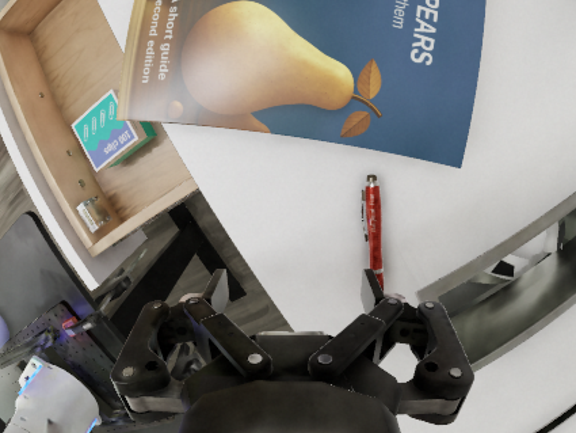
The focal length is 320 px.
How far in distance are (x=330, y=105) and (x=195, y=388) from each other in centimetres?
16.5

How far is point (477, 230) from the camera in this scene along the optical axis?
10.02 inches

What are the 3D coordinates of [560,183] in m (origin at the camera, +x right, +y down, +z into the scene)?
(0.277, -0.035, 0.239)

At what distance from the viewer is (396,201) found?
247 mm

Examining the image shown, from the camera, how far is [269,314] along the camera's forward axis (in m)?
1.296

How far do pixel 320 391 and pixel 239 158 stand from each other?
0.194m

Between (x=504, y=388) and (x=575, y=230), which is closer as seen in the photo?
(x=504, y=388)

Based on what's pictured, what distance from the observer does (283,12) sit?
166mm

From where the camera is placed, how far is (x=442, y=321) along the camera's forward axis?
0.422 ft

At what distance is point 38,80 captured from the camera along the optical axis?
0.334 m

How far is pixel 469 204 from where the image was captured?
0.247 m

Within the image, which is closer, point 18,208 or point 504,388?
point 504,388

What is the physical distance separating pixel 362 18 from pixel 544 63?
19.7 centimetres

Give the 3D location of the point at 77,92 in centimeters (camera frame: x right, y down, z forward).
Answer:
(-30.0, -17.6, 36.1)

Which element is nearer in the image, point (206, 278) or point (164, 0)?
point (164, 0)

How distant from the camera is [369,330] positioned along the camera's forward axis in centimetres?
12.2

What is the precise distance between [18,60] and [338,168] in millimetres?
463
